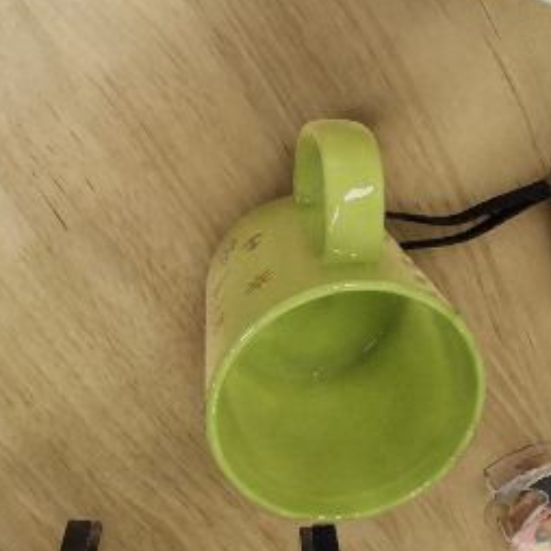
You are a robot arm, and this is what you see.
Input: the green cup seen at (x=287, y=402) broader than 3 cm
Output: Yep.
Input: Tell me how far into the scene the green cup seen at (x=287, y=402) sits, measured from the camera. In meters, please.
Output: It's 0.260 m away.
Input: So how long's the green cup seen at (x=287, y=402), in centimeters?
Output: That's around 11.8 cm.
